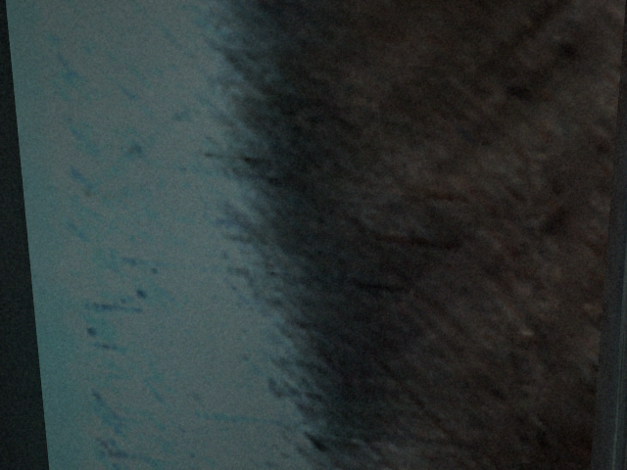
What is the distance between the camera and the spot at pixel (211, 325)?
50.1 centimetres

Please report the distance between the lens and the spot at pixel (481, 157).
45.8 centimetres

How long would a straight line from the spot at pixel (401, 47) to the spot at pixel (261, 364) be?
10.0 centimetres

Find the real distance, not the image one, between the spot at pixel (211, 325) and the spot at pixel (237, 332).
0.7 centimetres

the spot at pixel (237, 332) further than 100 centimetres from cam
no

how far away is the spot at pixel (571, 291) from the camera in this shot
47.0 centimetres

